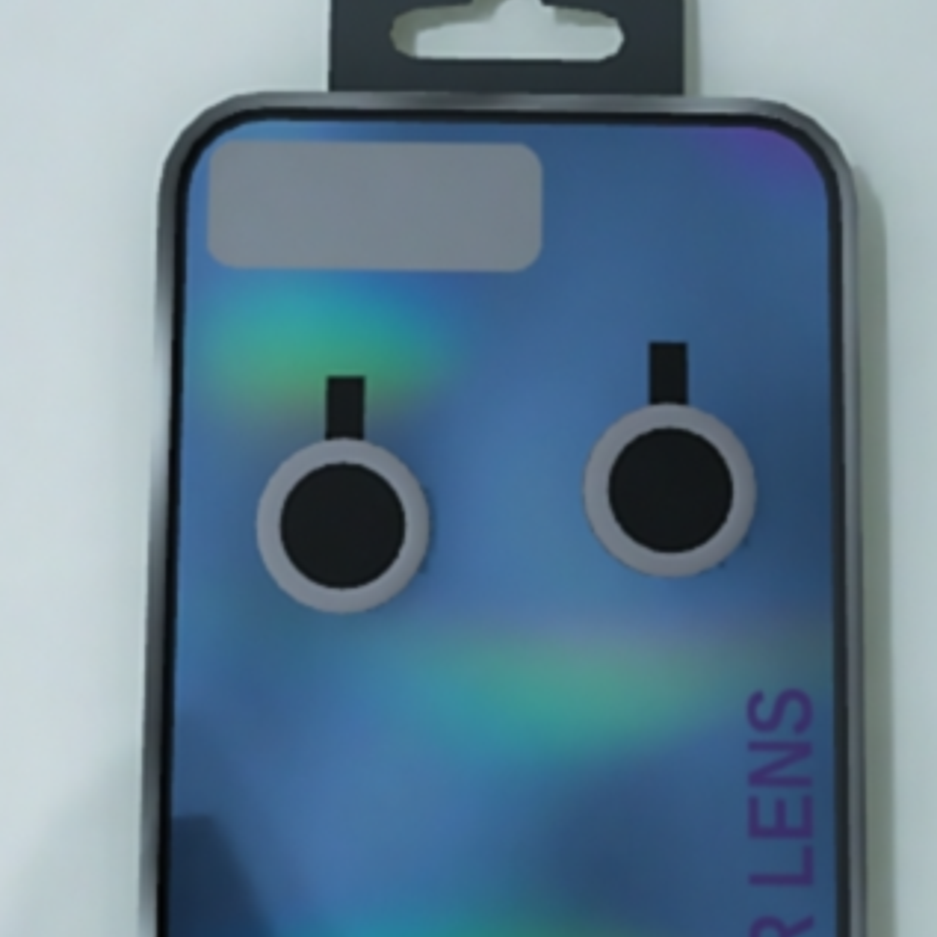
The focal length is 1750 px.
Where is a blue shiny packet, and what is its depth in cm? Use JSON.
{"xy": [391, 849], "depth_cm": 13.2}
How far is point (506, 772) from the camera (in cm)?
13.3
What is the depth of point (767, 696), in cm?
13.3
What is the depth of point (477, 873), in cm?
13.2
